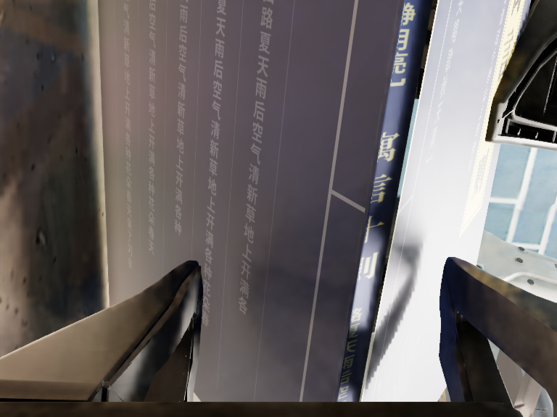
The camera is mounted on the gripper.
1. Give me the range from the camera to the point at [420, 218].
5.5 in.
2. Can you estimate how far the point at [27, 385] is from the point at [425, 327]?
5.4 in.
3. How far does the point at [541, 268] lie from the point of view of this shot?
17.5 in.
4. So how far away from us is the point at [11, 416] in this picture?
2.9 in.
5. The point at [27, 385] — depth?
3.1 in.
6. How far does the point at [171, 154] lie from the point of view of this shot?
7.1 in.
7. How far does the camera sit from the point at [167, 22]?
6.6 in.
